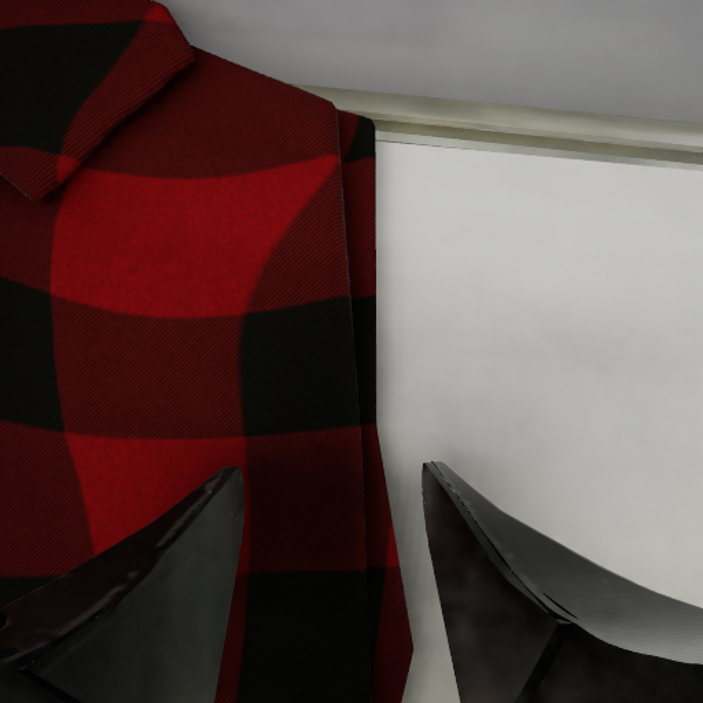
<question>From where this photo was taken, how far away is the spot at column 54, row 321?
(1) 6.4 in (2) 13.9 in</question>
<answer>1</answer>
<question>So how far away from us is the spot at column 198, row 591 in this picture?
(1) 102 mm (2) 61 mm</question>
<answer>1</answer>
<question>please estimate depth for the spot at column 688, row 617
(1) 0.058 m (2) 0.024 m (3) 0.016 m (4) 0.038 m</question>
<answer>1</answer>
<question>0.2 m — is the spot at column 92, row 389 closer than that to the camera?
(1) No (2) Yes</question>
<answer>2</answer>
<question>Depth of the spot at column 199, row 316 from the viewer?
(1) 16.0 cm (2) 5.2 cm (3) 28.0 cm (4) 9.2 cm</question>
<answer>1</answer>
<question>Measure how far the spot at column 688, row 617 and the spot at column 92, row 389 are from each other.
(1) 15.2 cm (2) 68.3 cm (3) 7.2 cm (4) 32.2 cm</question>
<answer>1</answer>
